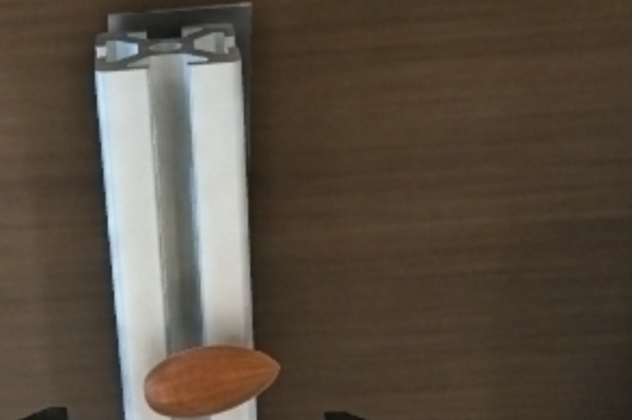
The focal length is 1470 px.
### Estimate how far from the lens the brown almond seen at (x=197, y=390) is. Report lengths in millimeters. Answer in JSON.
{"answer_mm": 211}

